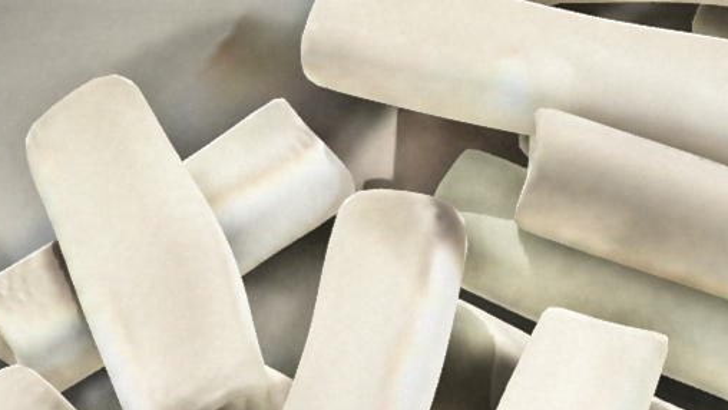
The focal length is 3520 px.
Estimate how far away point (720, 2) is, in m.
0.516
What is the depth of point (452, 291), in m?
0.492
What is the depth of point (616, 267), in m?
0.505
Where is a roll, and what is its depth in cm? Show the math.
Location: (118, 234)
Edge pixels: (77, 296), (226, 239)
Size in pixels = √((226 - 77)² + (296 - 239)²) = 160 px
Actual size ≈ 2.2 cm
Depth = focal length · actual size / size in pixels = 3520 · 2.2 / 160 = 48.4 cm
